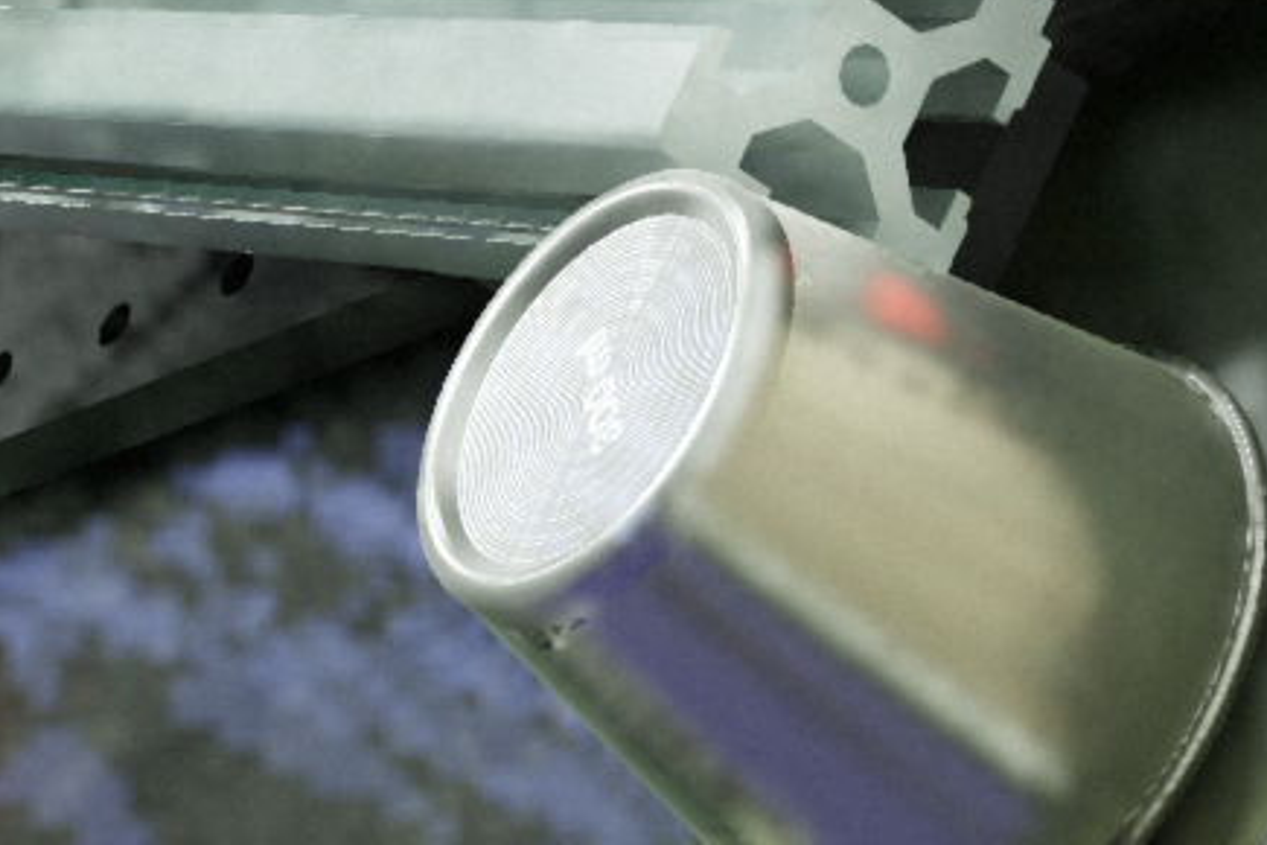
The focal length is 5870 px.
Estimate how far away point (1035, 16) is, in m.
0.63
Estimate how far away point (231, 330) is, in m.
0.73
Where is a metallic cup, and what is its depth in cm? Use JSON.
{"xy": [621, 488], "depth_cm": 55.6}
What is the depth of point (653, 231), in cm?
57.4
